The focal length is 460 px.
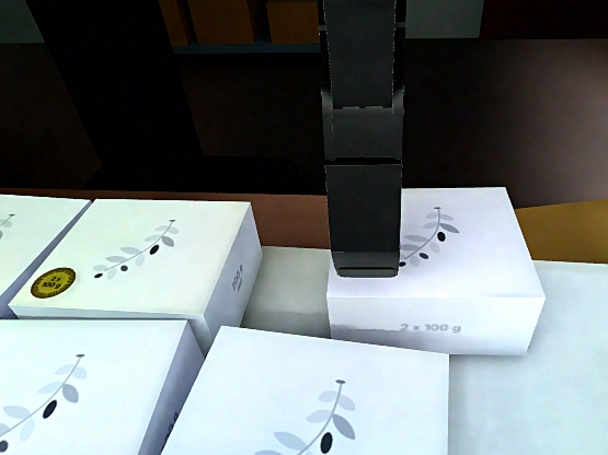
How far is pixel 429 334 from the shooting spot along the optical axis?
23.1 centimetres

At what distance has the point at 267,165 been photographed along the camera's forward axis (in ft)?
4.099

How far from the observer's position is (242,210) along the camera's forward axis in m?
0.279

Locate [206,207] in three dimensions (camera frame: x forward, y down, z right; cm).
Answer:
(28.6, -1.2, -5.9)

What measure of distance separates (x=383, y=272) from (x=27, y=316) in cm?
18.4

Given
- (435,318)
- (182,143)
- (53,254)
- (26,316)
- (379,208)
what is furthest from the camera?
(182,143)

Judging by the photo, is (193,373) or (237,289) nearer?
(193,373)

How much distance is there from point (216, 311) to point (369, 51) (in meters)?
0.156

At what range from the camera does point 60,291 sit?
0.243 metres

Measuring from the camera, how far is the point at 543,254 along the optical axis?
1061 mm

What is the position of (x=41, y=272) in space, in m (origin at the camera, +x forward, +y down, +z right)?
(0.257, 0.024, -0.139)

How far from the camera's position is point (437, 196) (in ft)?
0.884

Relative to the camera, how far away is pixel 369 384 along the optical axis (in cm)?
18.2

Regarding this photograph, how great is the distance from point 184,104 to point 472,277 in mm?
944

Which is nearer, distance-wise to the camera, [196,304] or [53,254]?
[196,304]

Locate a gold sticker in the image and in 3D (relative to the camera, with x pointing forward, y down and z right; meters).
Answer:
(55,283), at (0.248, 0.029, -0.127)

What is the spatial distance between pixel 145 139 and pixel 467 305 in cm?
85.2

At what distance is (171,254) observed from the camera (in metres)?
0.256
